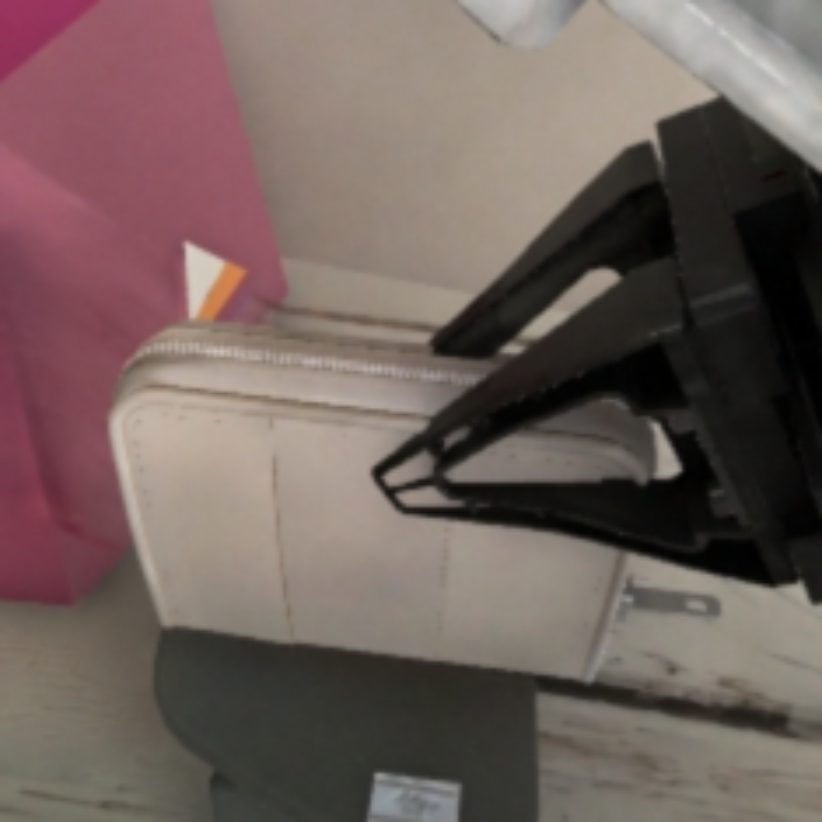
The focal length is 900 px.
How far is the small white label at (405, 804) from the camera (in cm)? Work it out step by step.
Physical span ≈ 2.1 cm
Endpoints: (371, 799), (457, 813)
Span in pixels = √((457 − 371)² + (813 − 799)²) = 87 px
Distance = focal length × physical span / span in pixels = 900 × 2.1 / 87 = 21.7 cm
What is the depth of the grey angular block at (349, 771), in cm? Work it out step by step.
Physical span ≈ 9.0 cm
Endpoints: (188, 750), (538, 797)
Span in pixels = √((538 − 188)² + (797 − 750)²) = 353 px
Distance = focal length × physical span / span in pixels = 900 × 9.0 / 353 = 22.9 cm
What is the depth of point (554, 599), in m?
0.201
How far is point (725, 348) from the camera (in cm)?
13.2
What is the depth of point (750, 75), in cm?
11.9
